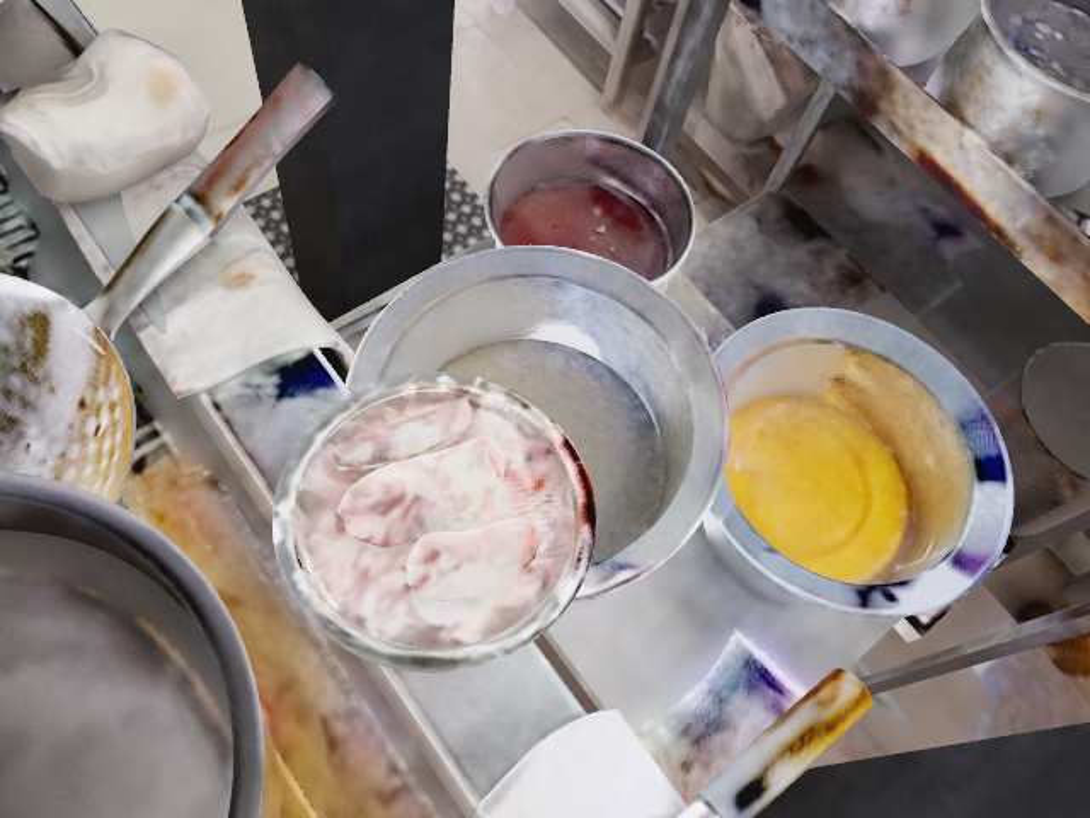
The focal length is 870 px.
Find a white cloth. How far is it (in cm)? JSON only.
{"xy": [271, 316], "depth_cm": 54.4}
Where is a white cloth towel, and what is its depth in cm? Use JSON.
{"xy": [84, 128], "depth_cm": 52.8}
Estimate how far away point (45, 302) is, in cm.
53.6
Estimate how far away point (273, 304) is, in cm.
54.9
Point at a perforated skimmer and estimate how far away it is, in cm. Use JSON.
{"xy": [58, 413], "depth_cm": 54.5}
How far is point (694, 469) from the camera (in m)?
0.656
